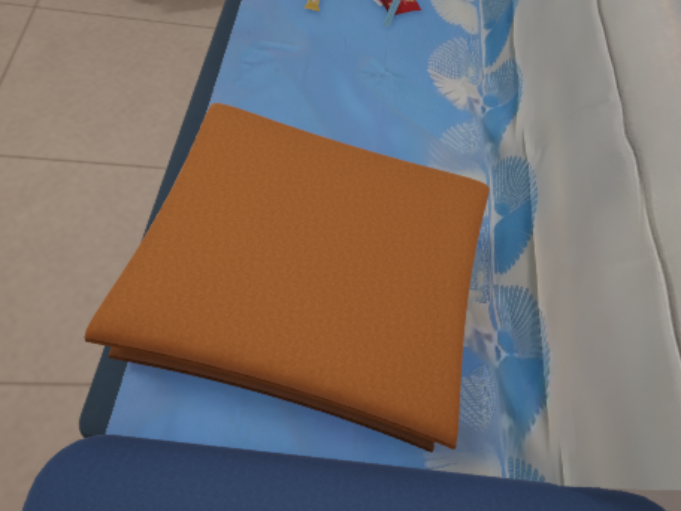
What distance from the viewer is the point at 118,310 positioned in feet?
1.880

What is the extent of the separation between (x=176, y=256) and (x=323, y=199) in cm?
21.8

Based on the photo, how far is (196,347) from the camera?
570mm

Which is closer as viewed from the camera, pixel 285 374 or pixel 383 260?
pixel 285 374

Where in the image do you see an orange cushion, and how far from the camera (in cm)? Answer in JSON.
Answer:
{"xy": [275, 295], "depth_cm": 59.8}

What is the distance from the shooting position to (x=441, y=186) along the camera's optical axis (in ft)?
2.332

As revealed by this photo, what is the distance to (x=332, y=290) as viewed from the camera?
0.611 m

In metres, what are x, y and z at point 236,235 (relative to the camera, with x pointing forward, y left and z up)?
(0.628, 0.143, 0.028)

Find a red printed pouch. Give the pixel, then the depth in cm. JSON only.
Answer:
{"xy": [406, 5], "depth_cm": 119.2}

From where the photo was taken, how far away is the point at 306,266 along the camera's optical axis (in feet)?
2.037

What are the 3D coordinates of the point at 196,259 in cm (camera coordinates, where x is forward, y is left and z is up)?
(60.6, 19.1, -0.5)

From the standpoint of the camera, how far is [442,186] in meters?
0.711

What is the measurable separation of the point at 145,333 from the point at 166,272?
8.0cm

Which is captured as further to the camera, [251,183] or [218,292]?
[251,183]

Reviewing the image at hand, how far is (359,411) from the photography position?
0.600m

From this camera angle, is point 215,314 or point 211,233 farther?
point 211,233

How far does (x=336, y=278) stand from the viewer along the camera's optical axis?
2.031 ft

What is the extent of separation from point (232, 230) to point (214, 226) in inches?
1.00

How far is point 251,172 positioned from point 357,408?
0.367 metres
